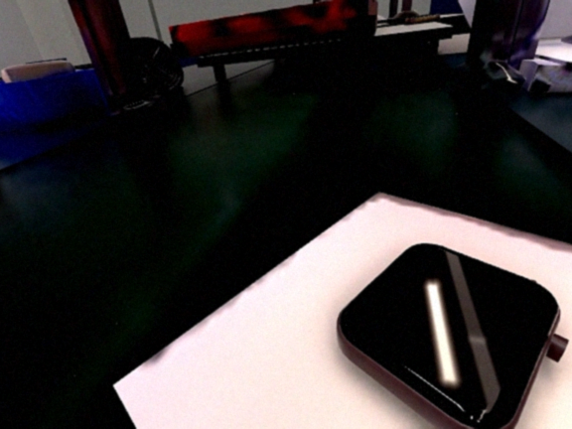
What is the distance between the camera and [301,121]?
277mm

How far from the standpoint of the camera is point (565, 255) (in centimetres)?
9.5

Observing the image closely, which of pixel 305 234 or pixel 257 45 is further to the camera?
pixel 257 45

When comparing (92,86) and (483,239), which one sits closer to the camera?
(483,239)

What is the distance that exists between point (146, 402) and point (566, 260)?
121mm

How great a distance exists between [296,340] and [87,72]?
489 millimetres

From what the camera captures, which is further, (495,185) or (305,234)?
(495,185)

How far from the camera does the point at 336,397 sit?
0.065m

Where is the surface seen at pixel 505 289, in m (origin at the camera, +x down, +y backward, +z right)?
(0.017, -0.072, 0.051)

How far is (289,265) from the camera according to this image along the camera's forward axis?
0.102 metres

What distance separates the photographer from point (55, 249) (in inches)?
5.17

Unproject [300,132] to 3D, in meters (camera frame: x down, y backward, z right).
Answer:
(-0.067, -0.248, 0.011)

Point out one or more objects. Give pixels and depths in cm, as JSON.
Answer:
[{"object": "red tray", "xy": [250, 43], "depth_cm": 53.7}, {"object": "black watch case", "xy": [489, 333], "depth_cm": 6.3}]

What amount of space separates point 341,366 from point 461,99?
0.295 m

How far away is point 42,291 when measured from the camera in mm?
108

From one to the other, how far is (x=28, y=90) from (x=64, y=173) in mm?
214

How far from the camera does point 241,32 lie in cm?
56.1

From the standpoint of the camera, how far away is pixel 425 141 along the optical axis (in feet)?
0.662
